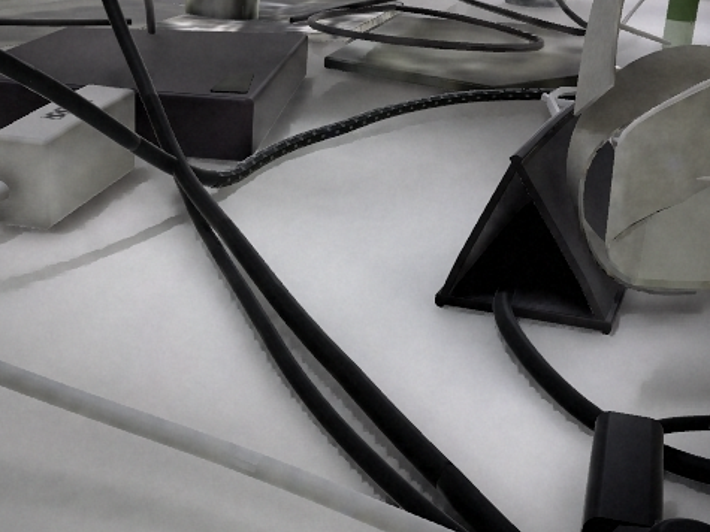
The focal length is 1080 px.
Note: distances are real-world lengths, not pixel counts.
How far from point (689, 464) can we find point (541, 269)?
4.70 inches

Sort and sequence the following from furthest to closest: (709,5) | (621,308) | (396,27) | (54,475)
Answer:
(709,5), (396,27), (621,308), (54,475)

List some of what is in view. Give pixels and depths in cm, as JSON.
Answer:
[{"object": "headset", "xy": [697, 105], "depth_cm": 26.3}]

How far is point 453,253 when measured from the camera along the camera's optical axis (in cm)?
36.0

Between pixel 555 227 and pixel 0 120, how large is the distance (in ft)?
0.824

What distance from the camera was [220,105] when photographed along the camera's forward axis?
17.24 inches

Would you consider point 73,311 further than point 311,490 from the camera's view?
Yes

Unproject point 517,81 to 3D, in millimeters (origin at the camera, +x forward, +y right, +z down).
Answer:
(639, 96, -109)

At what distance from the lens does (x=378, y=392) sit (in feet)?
0.786

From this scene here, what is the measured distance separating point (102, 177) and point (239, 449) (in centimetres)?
22.1

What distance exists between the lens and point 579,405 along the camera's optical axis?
24.9cm

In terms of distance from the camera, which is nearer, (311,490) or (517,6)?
(311,490)

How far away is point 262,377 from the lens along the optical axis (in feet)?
0.860

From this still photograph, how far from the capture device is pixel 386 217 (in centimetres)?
39.2

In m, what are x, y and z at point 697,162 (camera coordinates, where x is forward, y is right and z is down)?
(0.264, 0.084, -0.025)

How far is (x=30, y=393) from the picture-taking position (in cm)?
20.2

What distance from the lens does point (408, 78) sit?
0.645m

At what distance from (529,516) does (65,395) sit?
0.092m
